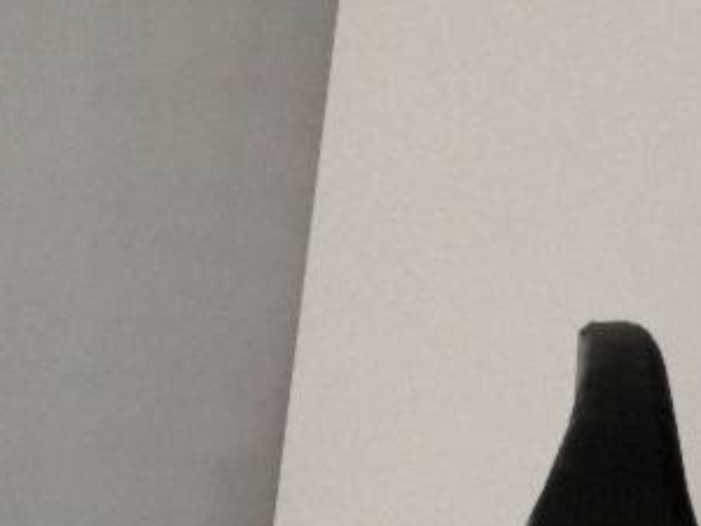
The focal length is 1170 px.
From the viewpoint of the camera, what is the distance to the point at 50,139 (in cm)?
54.0

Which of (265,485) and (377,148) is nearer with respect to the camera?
(377,148)

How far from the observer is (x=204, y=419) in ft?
1.965

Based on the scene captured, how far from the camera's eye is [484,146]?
1.436 ft

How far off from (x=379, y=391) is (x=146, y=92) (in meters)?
0.182

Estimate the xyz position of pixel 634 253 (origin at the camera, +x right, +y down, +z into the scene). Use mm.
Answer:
(90, -3, 366)

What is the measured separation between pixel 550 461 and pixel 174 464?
0.835ft

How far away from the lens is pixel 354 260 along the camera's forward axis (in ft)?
1.708

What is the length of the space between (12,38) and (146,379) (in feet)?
0.561

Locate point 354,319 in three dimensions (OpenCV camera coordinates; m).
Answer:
(0.002, 0.025, 0.519)

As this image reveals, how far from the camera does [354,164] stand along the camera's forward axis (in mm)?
523

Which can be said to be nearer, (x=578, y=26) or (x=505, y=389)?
(x=578, y=26)

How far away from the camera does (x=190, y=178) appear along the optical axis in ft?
1.887

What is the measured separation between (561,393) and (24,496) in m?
0.288

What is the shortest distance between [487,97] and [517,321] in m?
0.086

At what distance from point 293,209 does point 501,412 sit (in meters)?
0.216

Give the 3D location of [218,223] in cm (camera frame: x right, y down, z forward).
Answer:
(-6.5, -1.9, 58.6)

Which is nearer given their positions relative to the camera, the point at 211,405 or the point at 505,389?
the point at 505,389

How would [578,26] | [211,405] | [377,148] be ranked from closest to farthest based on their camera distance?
[578,26], [377,148], [211,405]

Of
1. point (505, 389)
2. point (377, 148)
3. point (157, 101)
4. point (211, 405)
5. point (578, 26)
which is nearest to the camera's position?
point (578, 26)

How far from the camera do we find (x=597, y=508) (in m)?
0.075

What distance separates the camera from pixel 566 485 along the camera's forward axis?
7.8 cm

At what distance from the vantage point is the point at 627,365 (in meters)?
0.094
